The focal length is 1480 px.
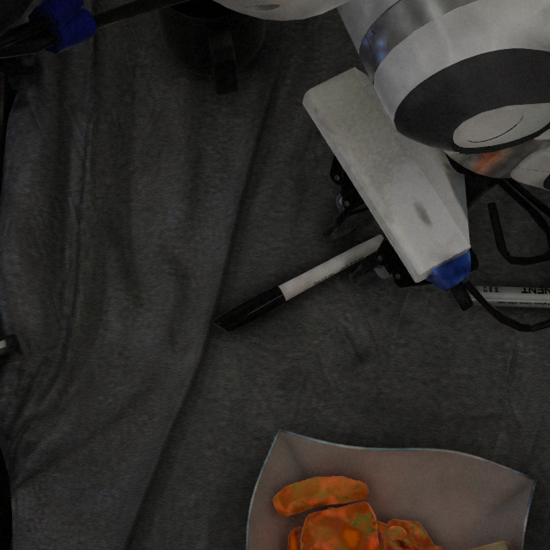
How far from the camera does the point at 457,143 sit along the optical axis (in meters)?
0.790

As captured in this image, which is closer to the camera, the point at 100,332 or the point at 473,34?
the point at 473,34

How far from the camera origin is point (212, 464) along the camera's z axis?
1.032m

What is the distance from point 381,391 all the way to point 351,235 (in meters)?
0.118

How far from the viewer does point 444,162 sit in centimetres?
89.7

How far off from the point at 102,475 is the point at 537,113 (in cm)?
42.2

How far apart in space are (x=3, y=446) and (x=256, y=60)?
1.124ft

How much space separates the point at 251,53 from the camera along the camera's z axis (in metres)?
1.096

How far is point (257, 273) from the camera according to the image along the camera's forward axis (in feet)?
3.513

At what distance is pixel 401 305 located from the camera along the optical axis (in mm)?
1065

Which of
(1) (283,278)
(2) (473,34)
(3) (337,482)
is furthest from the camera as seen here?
(1) (283,278)

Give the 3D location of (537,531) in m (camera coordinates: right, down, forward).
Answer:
(0.181, 0.177, 1.020)

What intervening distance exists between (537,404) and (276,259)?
0.213 m

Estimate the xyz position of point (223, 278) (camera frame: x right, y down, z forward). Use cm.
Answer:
(-3.8, 0.2, 106.9)

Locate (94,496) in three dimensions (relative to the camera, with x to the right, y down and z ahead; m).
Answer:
(-0.125, 0.154, 1.028)

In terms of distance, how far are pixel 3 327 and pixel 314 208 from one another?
0.789 ft

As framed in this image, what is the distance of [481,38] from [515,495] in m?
0.361

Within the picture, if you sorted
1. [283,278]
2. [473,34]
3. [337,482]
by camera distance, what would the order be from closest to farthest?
[473,34]
[337,482]
[283,278]

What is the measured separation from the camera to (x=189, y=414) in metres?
1.044

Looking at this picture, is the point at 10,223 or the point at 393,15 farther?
the point at 10,223

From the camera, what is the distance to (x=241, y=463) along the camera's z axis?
3.388 feet

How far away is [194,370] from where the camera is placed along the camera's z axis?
1.048 meters
